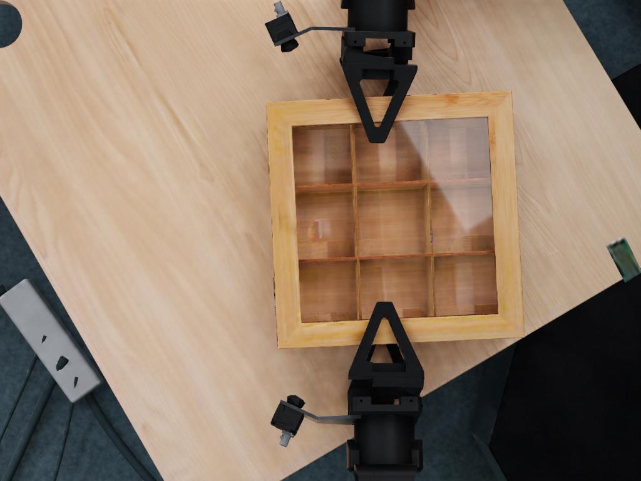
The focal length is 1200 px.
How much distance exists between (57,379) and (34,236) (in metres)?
0.607

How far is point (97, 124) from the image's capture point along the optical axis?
123.0cm

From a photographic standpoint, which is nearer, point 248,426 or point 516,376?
point 248,426

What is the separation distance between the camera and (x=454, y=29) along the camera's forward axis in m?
1.233

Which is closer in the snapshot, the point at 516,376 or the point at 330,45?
the point at 330,45

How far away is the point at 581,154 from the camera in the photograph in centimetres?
122.6

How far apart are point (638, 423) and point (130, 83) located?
0.810m

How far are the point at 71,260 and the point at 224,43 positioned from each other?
27.1cm

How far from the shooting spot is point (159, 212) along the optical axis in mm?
1226

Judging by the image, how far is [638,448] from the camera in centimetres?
157.9

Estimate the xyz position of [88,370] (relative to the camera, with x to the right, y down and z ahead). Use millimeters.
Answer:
(-344, 193, 1786)

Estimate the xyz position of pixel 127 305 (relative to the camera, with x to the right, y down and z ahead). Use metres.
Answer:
(-0.196, 0.066, 1.222)

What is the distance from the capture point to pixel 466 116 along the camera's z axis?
43.89 inches

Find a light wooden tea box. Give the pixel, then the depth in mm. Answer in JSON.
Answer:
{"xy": [352, 234], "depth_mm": 1116}

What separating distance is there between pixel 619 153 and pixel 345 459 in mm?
769

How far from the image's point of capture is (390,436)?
1.098 meters

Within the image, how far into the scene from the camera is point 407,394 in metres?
1.096

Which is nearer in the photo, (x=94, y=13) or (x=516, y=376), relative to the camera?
(x=94, y=13)
